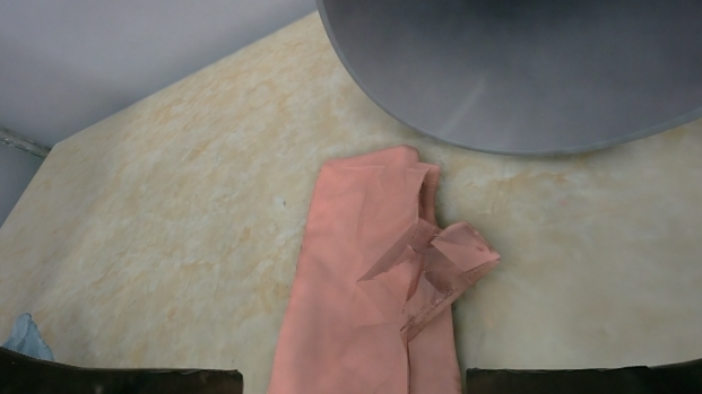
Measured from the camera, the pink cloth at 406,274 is 0.201 meters away.
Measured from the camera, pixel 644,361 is 0.157 meters away.
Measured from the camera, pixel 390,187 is 0.235 meters away.
